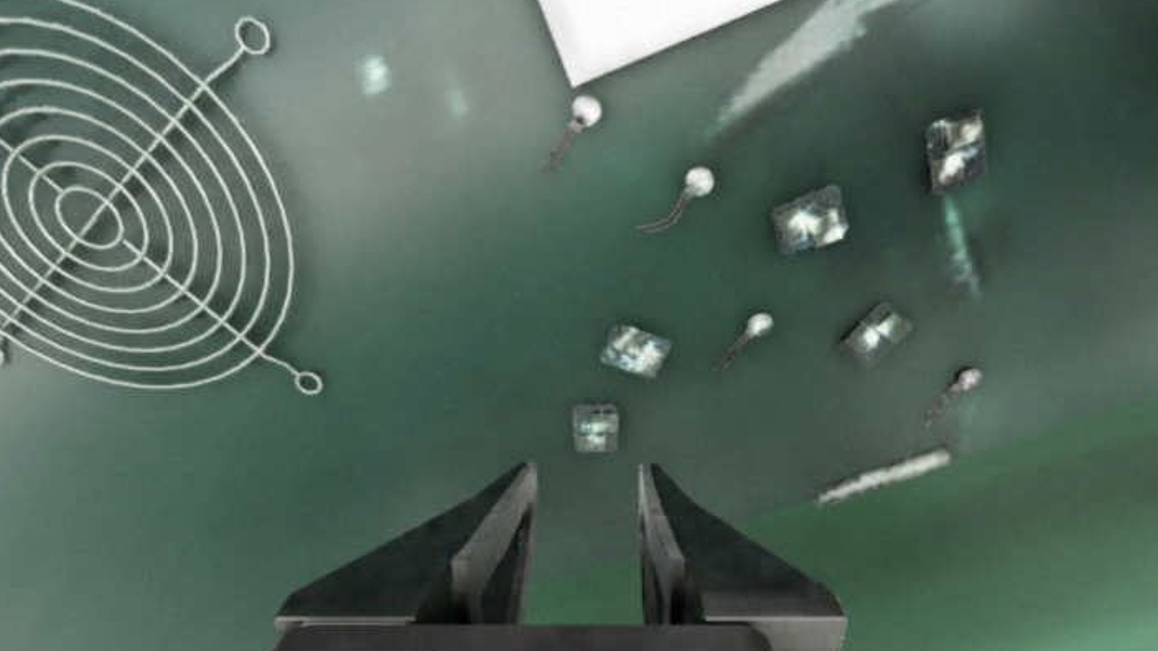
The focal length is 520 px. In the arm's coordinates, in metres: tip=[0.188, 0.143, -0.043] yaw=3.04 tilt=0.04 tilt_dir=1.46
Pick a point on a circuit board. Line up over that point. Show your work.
Circuit board: pixel (602, 437)
Where the gripper would land: (593, 415)
Offset right in the image ≈ 0.003 m
Offset up in the image ≈ -0.009 m
Image right, in the arm's axes = (cos(yaw), sin(yaw)) = (cos(3.04), sin(3.04)) = (-0.995, 0.101)
Image up, in the arm's axes = (-sin(yaw), cos(yaw)) = (-0.101, -0.995)
Move = offset right × image right + offset up × image up = 0.003 × (-0.995, 0.101) + (-0.009) × (-0.101, -0.995) = (-0.002, 0.009) m
Goal = tip + move = (0.188, 0.143) + (-0.002, 0.009) = (0.186, 0.152) m
Distance to move = √((-0.002)² + 0.009²) = 0.009 m
Lined up before moving (within 0.02 m)? 0.009 < 0.02, so yes
